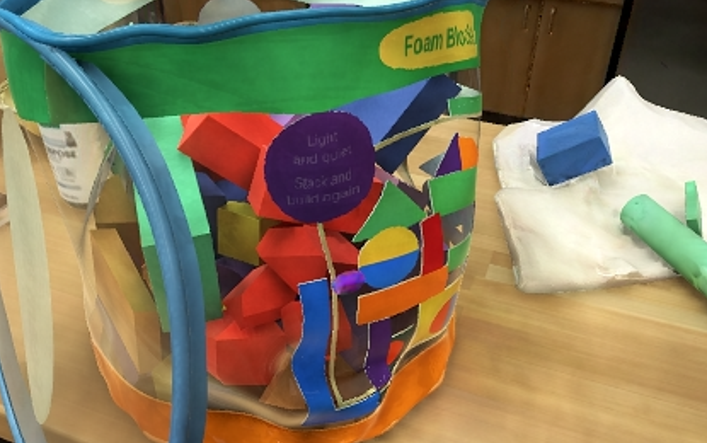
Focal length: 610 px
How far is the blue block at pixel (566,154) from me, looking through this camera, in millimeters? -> 653 millimeters
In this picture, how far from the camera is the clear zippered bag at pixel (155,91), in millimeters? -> 277 millimeters
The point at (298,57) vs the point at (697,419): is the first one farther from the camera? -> no
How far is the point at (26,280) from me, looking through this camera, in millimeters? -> 347 millimeters
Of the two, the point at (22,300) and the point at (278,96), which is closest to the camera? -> the point at (278,96)
